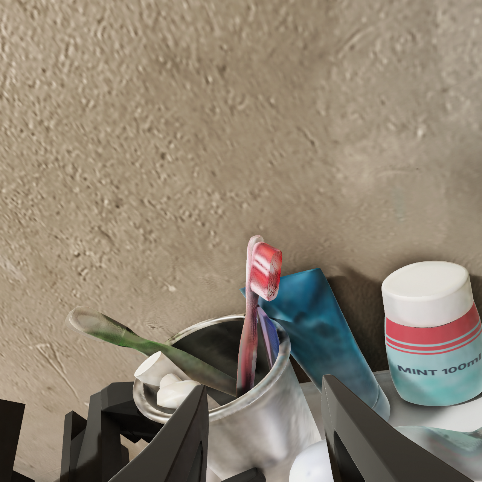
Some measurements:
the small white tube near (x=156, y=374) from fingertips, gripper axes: 5.2 cm to the left, then 5.1 cm down, then 6.8 cm forward
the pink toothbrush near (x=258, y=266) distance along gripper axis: 6.4 cm
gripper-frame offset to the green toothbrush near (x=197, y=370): 3.3 cm to the left, then 6.3 cm down, then 8.6 cm forward
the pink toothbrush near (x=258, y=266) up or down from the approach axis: up
